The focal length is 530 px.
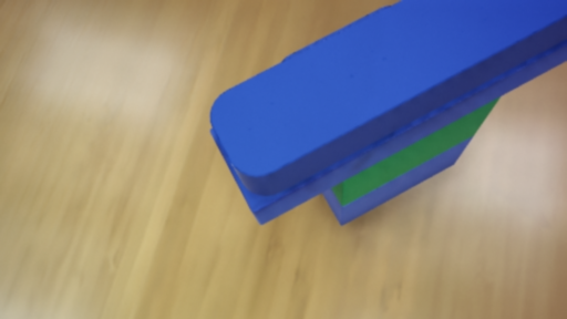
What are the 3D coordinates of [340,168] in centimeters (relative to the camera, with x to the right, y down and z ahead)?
(1.7, 0.3, 16.2)

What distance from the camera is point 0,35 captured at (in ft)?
0.99

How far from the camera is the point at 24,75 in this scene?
29.1 cm

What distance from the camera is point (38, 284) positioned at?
9.94 inches

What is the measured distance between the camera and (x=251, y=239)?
9.85 inches

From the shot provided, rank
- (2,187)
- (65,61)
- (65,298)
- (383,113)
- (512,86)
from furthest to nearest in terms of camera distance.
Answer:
(65,61) > (2,187) > (65,298) > (512,86) > (383,113)

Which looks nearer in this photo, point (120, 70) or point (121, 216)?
point (121, 216)

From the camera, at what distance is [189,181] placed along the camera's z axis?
0.26 m

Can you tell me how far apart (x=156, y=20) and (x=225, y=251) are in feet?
0.45

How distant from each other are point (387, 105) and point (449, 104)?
0.03 meters

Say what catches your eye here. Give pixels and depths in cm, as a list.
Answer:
- green block [442,137]: 19.3 cm
- long blue block [404,93]: 14.2 cm

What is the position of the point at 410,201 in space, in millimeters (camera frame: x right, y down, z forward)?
(60, 20, 249)

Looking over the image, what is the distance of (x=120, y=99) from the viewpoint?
0.28 metres

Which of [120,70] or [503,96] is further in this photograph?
[120,70]

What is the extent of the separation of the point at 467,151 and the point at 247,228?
0.11 meters

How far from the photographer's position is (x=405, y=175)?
219 millimetres

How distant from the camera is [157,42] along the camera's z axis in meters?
0.29

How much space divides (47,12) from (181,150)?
4.75 inches
